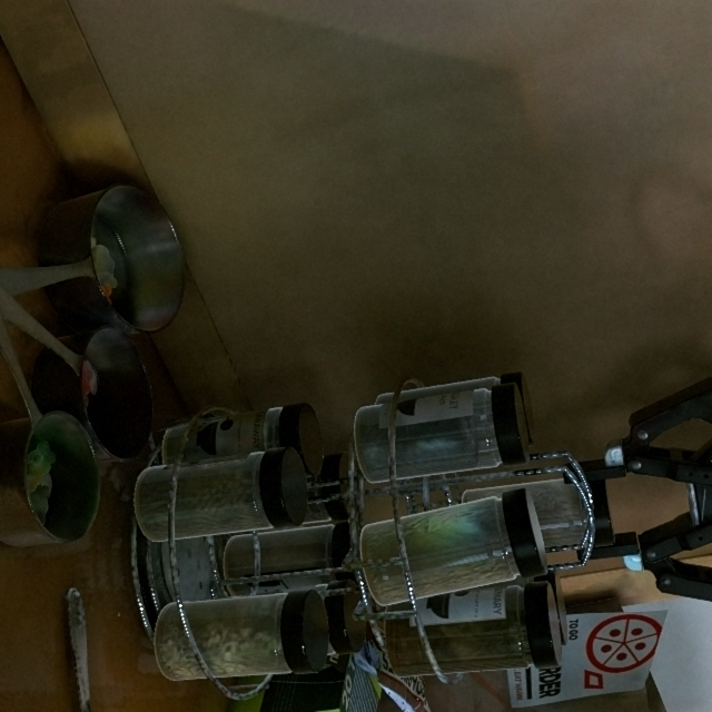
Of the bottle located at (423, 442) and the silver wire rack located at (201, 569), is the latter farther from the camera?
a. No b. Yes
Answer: b. Yes
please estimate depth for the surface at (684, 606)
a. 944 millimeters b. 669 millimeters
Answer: a. 944 millimeters
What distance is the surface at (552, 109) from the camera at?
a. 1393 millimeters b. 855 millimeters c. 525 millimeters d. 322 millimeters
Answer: c. 525 millimeters
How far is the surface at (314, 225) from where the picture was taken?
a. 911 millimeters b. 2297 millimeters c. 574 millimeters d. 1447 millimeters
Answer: c. 574 millimeters
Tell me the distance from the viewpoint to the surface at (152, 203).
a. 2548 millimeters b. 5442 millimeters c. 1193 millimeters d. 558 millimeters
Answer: d. 558 millimeters
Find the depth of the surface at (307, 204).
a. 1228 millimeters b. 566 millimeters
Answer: b. 566 millimeters
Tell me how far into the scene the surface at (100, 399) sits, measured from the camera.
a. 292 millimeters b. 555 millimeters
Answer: b. 555 millimeters
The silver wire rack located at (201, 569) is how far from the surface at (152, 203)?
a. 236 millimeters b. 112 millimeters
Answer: a. 236 millimeters
